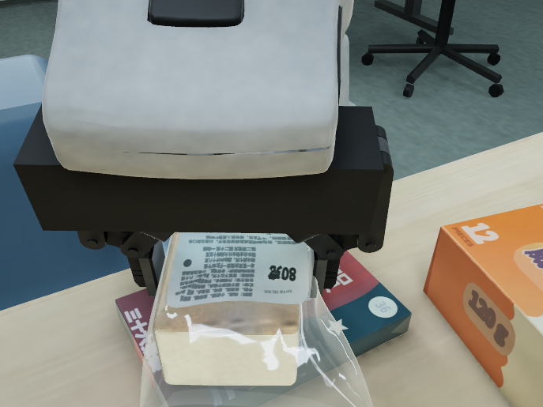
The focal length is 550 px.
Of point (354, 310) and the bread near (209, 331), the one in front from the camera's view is the bread near (209, 331).
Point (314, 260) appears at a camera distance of 274 mm.
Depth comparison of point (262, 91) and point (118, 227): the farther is point (118, 227).
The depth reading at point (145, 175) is 125 mm.
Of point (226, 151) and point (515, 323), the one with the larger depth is point (515, 323).
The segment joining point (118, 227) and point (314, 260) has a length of 139 mm.
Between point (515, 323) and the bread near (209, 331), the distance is 150 mm.
